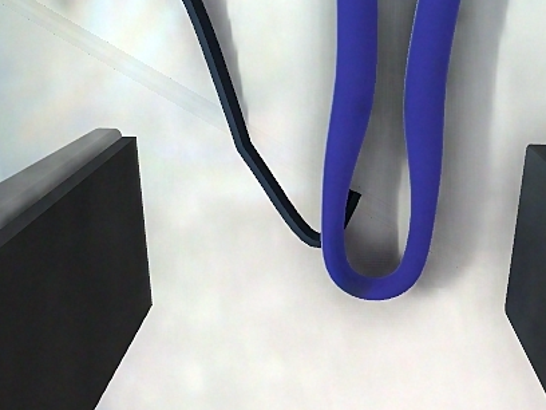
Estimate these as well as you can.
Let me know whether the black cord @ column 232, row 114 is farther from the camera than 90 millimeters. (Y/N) Y
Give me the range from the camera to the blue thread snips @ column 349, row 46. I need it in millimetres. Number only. 119
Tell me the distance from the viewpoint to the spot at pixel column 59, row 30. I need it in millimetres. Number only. 134
